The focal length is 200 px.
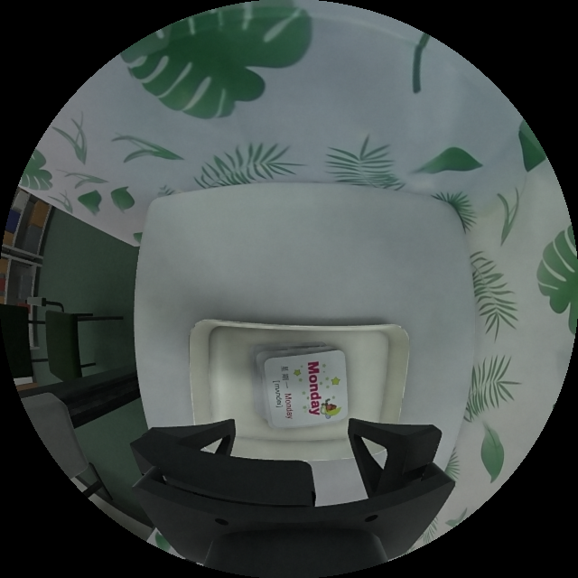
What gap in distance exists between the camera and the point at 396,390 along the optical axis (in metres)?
0.211

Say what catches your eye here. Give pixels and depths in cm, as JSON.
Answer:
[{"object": "chair", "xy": [66, 320], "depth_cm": 53.9}]

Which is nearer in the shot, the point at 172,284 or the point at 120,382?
the point at 172,284

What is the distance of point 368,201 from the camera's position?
276 mm

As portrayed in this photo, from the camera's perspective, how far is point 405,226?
0.271 metres

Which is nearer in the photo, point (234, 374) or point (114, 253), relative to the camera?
point (234, 374)

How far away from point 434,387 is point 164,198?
0.560 m

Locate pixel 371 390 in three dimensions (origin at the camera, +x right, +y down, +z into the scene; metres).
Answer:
(0.115, 0.141, 0.237)

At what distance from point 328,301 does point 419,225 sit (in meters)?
0.206

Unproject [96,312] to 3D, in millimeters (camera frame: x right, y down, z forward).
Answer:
(-1431, 178, 986)

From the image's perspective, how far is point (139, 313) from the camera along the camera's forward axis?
0.255 m

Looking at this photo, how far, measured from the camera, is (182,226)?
0.891ft

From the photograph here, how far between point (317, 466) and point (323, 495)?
0.288 ft

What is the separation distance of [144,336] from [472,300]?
0.563m

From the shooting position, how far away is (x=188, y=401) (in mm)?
238

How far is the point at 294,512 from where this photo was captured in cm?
2.8

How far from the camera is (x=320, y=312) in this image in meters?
0.255

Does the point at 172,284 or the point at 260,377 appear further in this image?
the point at 172,284
